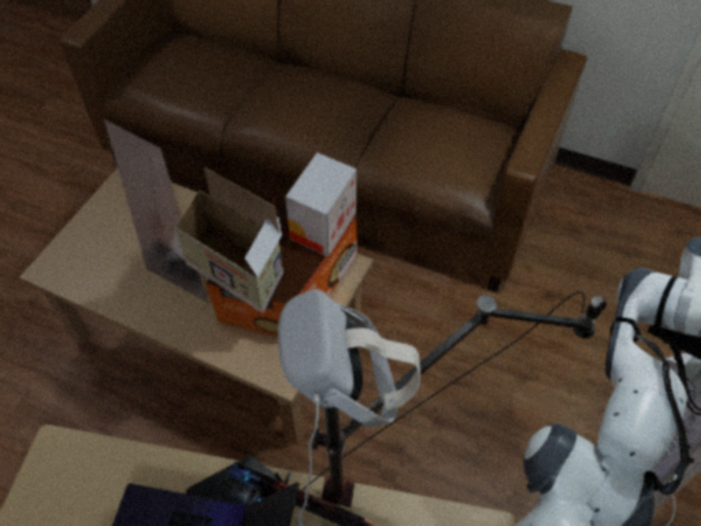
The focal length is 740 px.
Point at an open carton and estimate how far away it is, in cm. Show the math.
Pixel: (253, 260)
Opposite edges: (185, 212), (282, 266)
Apparent size = sqrt((282 - 185)**2 + (266 - 212)**2) = 111 px
Real size ~ 32.2 cm
Distance from the camera = focal length * real size / apparent size = 740 * 32.2 / 111 = 214.7 cm
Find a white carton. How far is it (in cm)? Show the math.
Pixel: (312, 214)
Opposite edges: (302, 244), (340, 161)
Apparent size = sqrt((340 - 302)**2 + (244 - 161)**2) = 91 px
Real size ~ 28.0 cm
Distance from the camera = focal length * real size / apparent size = 740 * 28.0 / 91 = 227.7 cm
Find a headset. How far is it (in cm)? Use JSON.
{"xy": [310, 349], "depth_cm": 111.6}
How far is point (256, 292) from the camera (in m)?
2.05
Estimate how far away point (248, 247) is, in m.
2.23
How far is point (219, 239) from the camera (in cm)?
228.7
